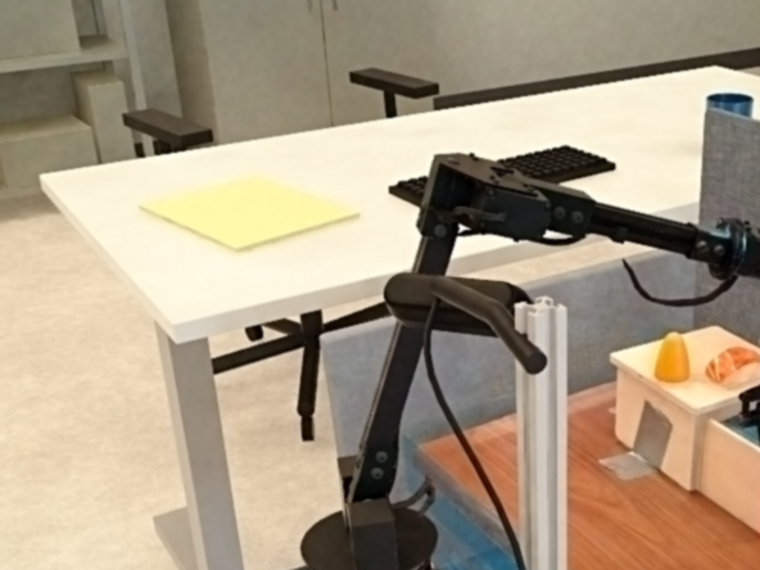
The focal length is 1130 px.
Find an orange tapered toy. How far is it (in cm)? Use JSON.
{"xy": [673, 367], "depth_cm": 111.9}
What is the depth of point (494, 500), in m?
0.579
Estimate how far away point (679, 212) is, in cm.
170.9
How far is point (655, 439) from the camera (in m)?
1.159
